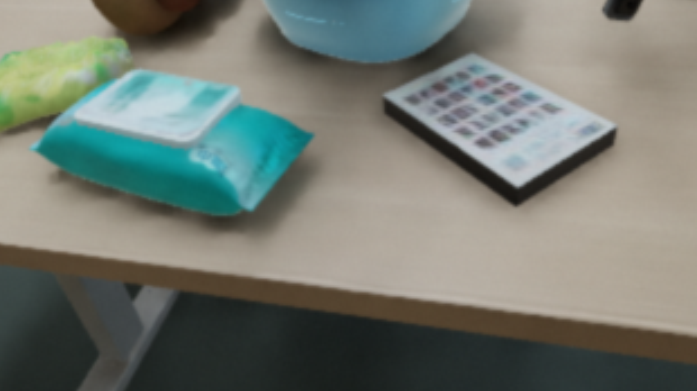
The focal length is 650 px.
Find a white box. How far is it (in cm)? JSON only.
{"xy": [475, 122], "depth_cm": 47.0}
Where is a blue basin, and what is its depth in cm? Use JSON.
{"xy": [349, 1], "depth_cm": 52.2}
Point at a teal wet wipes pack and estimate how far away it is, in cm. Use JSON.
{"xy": [189, 131], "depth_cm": 42.5}
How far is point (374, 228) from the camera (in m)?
0.422
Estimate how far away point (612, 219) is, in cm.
40.6
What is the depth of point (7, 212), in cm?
47.4
